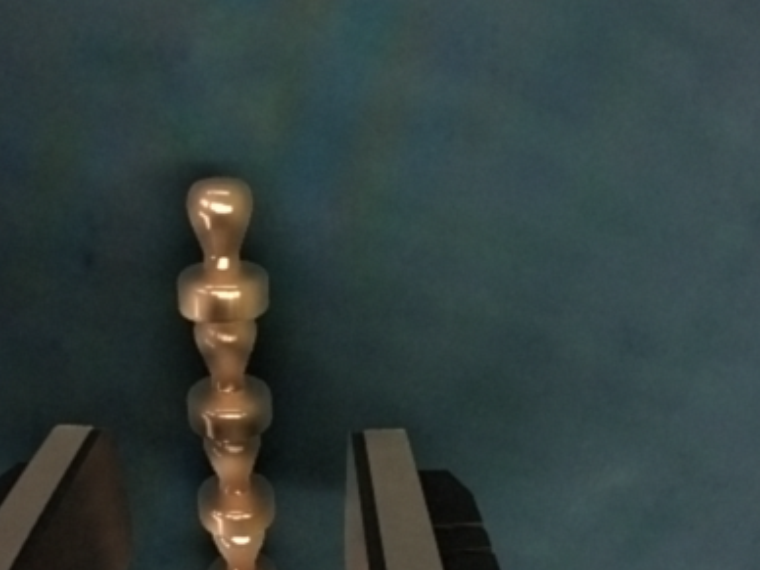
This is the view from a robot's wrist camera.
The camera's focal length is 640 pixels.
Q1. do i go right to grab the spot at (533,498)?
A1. yes

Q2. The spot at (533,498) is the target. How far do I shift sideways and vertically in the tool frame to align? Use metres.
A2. 0.046 m right, 0.011 m down

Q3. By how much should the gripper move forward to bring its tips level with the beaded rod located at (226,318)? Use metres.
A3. approx. 0.006 m

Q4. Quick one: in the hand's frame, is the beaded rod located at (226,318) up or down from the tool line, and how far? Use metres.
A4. 0.024 m up

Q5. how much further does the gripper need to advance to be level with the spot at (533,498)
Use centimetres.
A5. approx. 1.7 cm

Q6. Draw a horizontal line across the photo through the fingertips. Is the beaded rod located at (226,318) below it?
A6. no

